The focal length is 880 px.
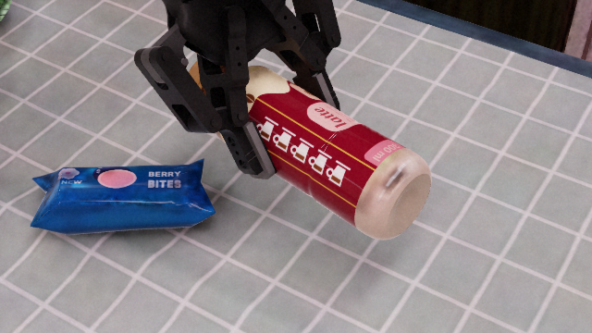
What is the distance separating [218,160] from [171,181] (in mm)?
65

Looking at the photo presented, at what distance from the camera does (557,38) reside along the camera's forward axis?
107.7 cm

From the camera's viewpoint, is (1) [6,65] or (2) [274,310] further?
(1) [6,65]

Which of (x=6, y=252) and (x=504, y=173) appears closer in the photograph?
(x=6, y=252)

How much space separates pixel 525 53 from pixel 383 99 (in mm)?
136

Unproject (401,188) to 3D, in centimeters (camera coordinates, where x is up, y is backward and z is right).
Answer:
(-1.2, -48.4, 5.9)

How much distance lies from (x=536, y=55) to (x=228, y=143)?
32.2 cm

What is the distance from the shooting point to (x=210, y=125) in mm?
497

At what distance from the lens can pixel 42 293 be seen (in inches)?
21.98

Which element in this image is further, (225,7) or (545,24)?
(545,24)

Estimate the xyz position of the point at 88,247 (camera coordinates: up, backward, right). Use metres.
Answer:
(-0.054, -0.579, -0.137)

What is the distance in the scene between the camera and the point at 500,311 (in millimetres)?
543

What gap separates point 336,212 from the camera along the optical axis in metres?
0.510

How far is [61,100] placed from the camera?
2.273 feet

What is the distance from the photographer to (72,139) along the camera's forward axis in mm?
661

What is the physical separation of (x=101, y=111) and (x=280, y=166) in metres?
0.218

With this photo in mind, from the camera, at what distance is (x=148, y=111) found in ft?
2.238
